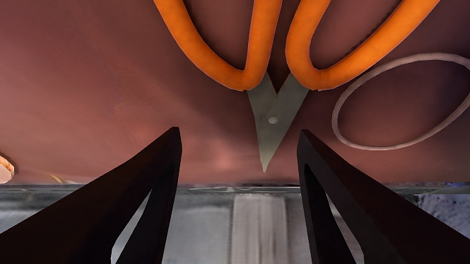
If we only count the gripper's forward direction, how far is the ring @ (456, 114) from the fingertips, in m? Number only.
Answer:
0.025
In gripper-forward terms, how far away is the orange handled scissors @ (256, 78) from the tips, in m? Number only.
Answer:
0.009
how far till the fingertips are even with the spot at pixel (191, 58)
In m, please. Number only.
Answer:
0.007
How far do the fingertips need to slide left or right to match up with the orange handled scissors @ (256, 78), in m? Number only. Count right as positive.
Answer:
+0.007
Quick one: fingertip distance to the spot at pixel (196, 44), in m? Number only.
Answer:
0.045
Lateral offset direction of the ring @ (456, 114) relative to the TCP: left or right?
Answer:
right
